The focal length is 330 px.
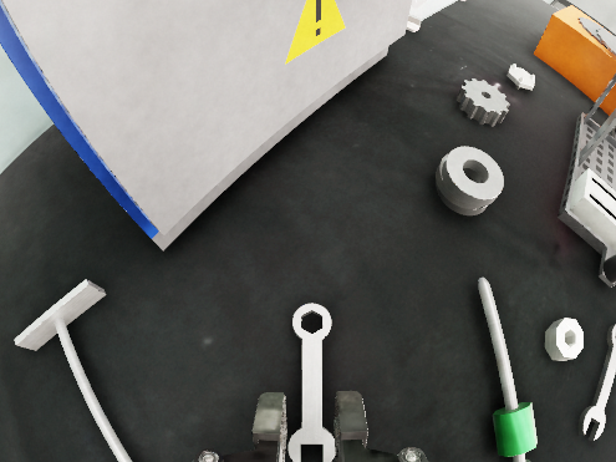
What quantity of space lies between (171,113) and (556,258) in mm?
219

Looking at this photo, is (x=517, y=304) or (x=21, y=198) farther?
(x=21, y=198)

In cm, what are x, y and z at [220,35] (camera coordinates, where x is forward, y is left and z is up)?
(9.5, 3.0, 6.7)

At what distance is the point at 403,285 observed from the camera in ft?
0.518

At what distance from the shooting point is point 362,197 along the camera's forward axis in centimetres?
18.1

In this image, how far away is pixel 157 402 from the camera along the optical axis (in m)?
0.131

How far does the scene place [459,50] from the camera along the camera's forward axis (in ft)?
0.847

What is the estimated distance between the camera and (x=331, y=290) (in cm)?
15.8

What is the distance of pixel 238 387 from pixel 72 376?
0.097 metres

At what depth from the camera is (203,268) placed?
16.3 cm

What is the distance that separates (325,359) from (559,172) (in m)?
0.214

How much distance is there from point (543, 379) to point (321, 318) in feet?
0.418

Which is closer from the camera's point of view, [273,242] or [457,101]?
[273,242]

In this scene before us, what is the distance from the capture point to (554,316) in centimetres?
14.6

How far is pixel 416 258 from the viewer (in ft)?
0.540

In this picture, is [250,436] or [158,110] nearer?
[158,110]

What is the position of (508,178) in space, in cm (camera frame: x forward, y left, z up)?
(18.9, -13.4, 3.5)
